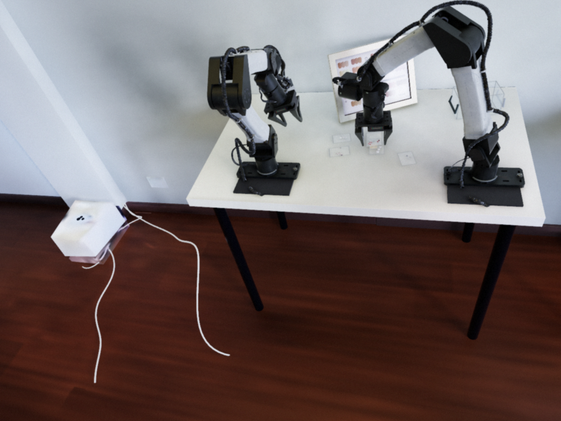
The surface at [498, 258]: more than 2 m from the lens or not?
no
Is the surface at [348, 110] further away from the camera than the white box at [89, 233]?
no
Pick the nearer of the surface at [514, 184] and the surface at [103, 213].
surface at [514, 184]
At what distance from the camera does the surface at [244, 74] appear in metres? Leave out the unit.
0.98
How far away does the surface at [400, 106] sit from the point where this was shot in metres? Leave out the unit.
1.43
Determine the distance from the white box at [89, 233] to the surface at [348, 110]. Answer in metres. Leave out the unit.
1.48
How far off is the surface at [416, 90] from whoever took this picture in metres? Leave out the unit.
1.42
